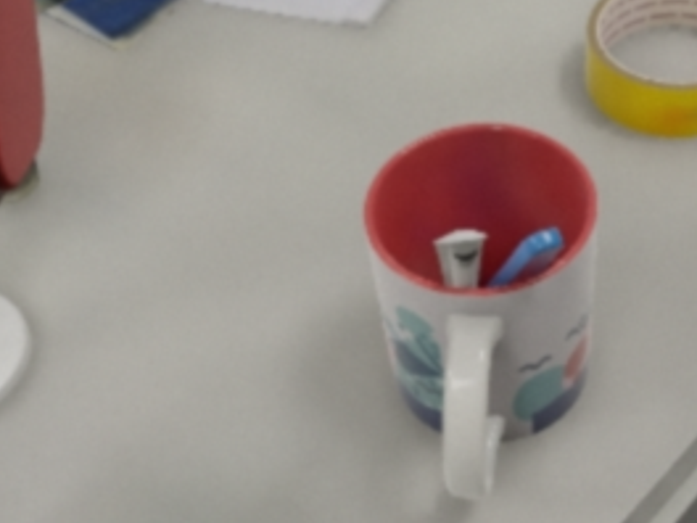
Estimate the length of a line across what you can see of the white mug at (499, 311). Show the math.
Real size ≈ 12.0 cm
Edges: (464, 124), (523, 438)
Size in pixels = √((523 - 464)² + (438 - 124)²) = 319 px
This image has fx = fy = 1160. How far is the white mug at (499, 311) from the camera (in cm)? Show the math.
Depth = focal length × real size / size in pixels = 1160 × 12.0 / 319 = 43.6 cm
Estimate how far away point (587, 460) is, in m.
0.446
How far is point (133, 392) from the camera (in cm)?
48.5
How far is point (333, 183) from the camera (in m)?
0.544
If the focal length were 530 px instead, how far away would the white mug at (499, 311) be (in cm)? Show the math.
Depth = focal length × real size / size in pixels = 530 × 12.0 / 319 = 19.9 cm
